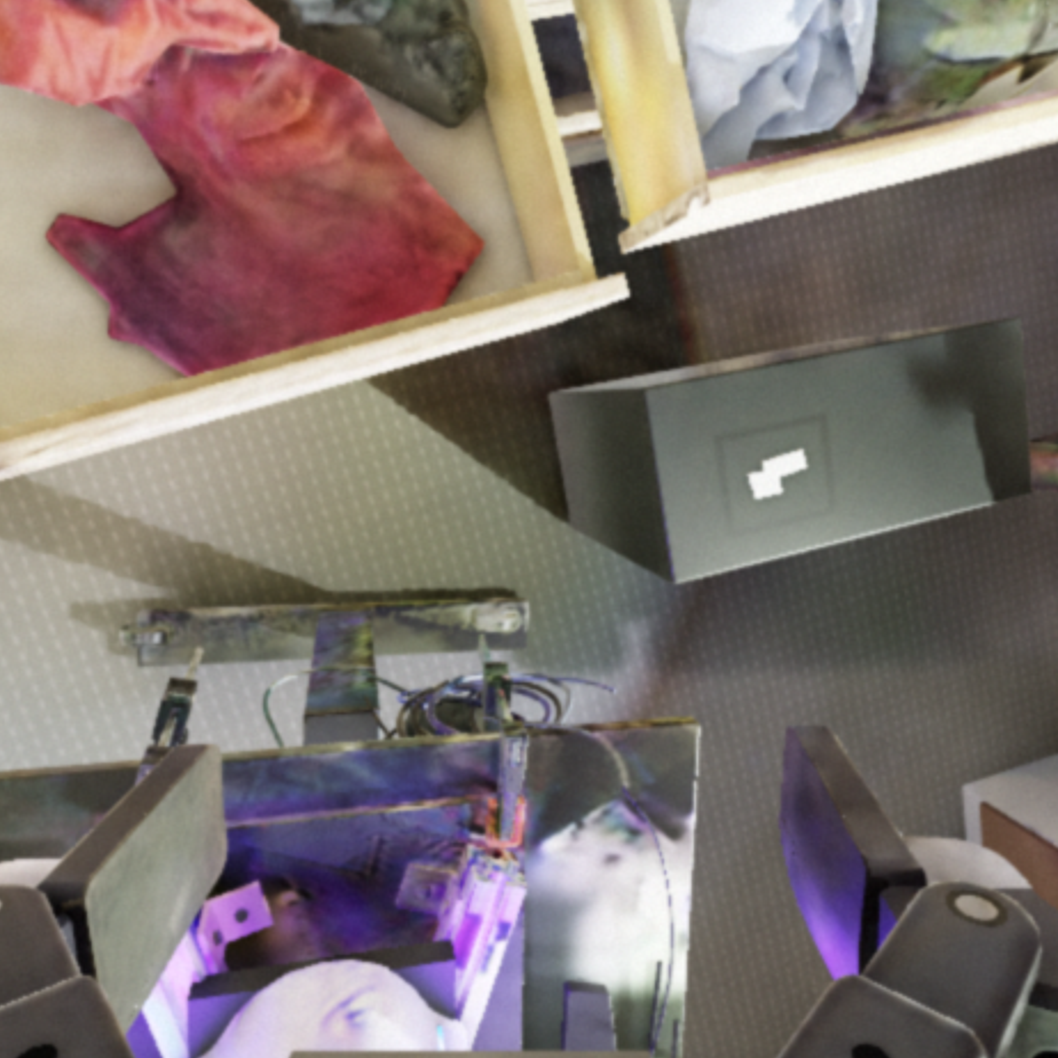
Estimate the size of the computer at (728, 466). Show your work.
True span ≈ 66.0 cm
Endpoints: (566, 496), (1027, 411)
Apparent span = √((1027 - 566)² + (496 - 411)²) = 469 px
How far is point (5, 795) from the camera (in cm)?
51.3
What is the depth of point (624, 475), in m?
1.02
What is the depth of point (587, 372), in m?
1.34
